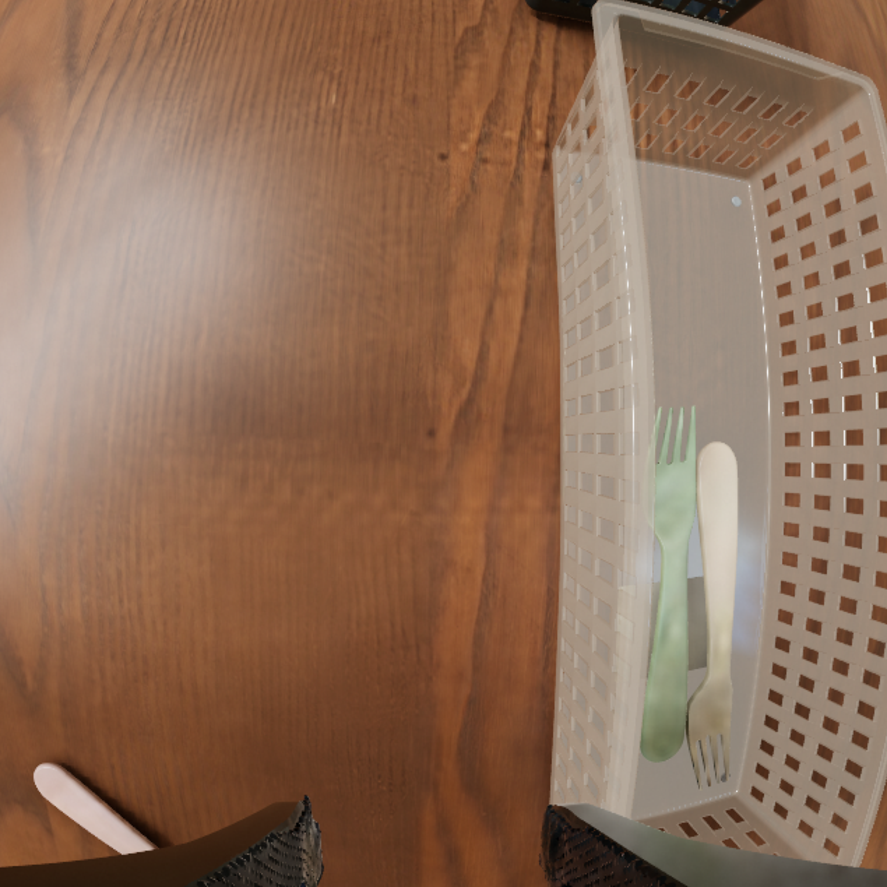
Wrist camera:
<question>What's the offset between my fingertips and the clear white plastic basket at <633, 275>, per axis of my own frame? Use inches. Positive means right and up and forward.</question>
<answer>[2.1, 4.4, 2.4]</answer>
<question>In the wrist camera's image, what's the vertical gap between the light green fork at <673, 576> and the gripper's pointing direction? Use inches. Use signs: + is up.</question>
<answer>0.6</answer>
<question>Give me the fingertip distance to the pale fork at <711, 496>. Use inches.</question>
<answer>7.8</answer>
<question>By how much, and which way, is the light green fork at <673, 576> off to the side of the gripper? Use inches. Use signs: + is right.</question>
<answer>3.9</answer>
